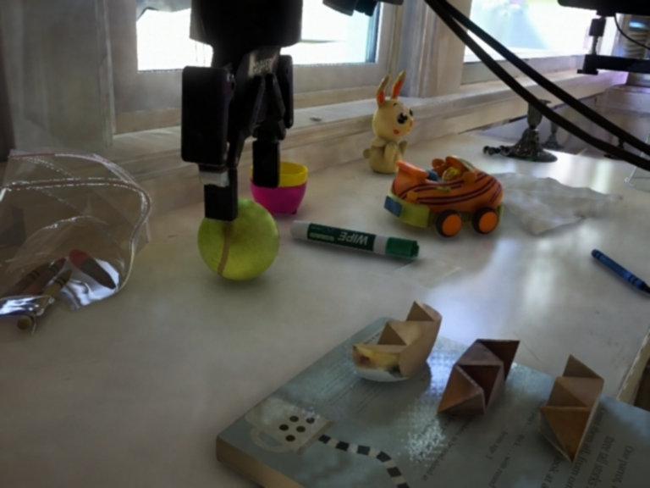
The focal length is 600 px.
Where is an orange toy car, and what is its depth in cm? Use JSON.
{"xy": [481, 197], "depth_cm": 60.2}
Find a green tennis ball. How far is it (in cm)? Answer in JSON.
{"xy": [241, 240], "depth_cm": 43.9}
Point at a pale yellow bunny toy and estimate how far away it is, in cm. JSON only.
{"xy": [392, 113], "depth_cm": 77.1}
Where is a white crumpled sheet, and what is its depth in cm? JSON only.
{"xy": [559, 206], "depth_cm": 69.3}
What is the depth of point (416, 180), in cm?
59.2
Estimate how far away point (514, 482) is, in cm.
26.3
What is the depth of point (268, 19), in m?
0.381
